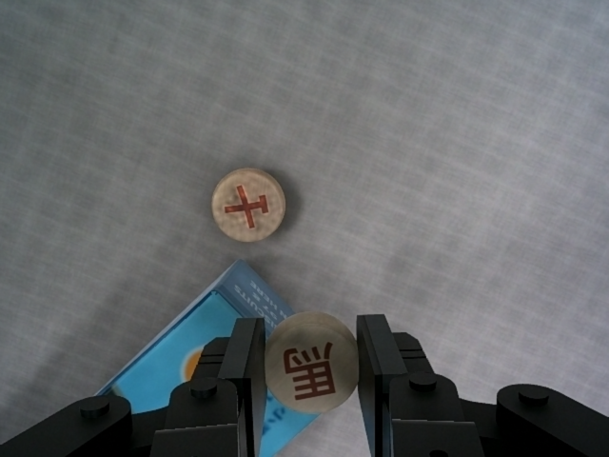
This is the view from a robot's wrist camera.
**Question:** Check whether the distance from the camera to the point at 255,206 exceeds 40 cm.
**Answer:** no

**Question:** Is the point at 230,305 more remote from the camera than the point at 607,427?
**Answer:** yes

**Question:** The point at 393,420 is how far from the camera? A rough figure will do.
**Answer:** around 9 cm

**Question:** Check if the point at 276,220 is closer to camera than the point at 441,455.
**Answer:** no

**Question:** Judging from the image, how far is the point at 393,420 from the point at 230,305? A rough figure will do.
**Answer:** around 9 cm

